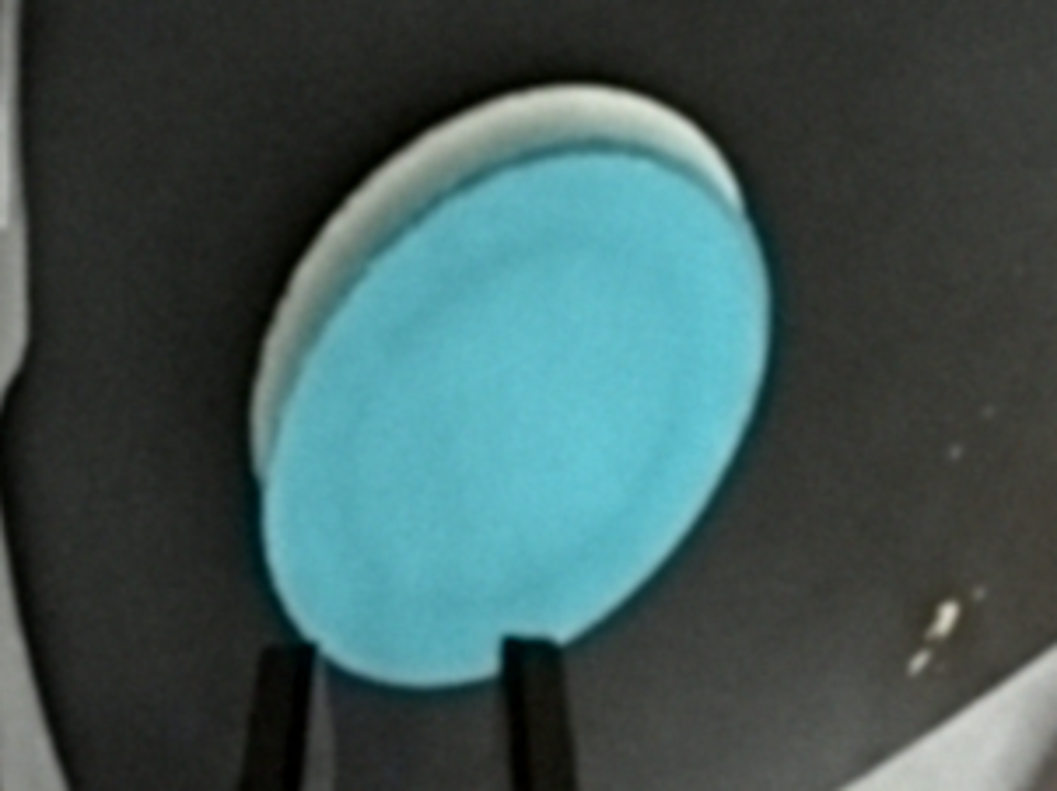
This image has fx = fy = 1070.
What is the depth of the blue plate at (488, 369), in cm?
17.6
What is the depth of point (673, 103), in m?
0.17
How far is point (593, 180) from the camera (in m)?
0.15
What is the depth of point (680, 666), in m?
0.29
